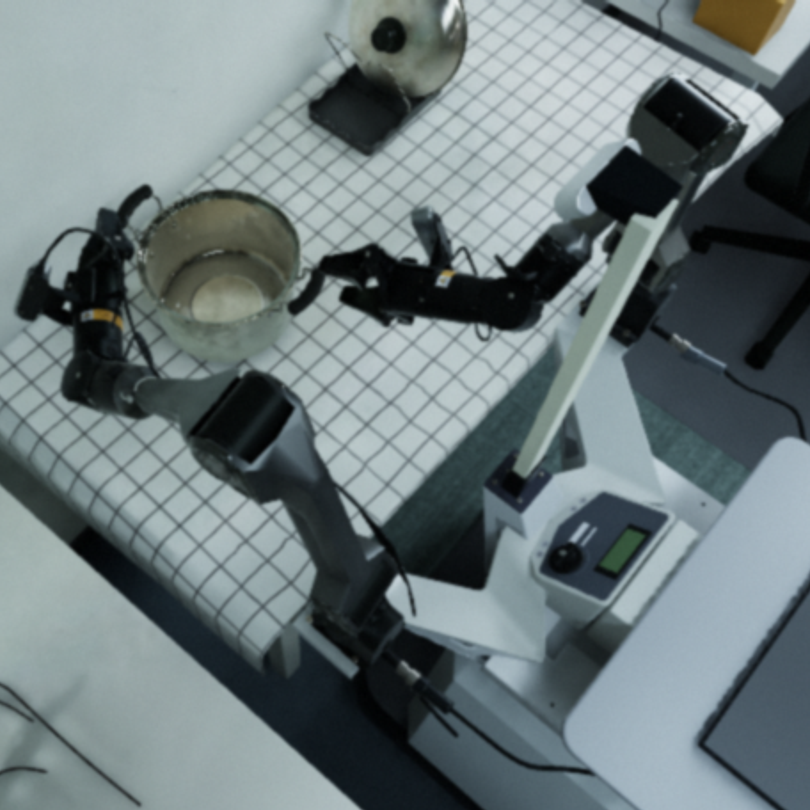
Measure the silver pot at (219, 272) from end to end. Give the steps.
Real size: about 24.5 cm
Edge pixels: (179, 199), (271, 346)
Size in the image = sqrt((271 - 179)^2 + (346 - 199)^2) = 173 px
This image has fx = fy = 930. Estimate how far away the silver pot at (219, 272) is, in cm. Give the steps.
Depth = focal length * real size / size in the image = 930 * 24.5 / 173 = 131.7 cm
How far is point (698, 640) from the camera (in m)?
1.103
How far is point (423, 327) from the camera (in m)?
1.363
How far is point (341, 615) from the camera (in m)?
0.990
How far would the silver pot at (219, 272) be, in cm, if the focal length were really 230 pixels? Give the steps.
Depth = focal length * real size / size in the image = 230 * 24.5 / 173 = 32.6 cm
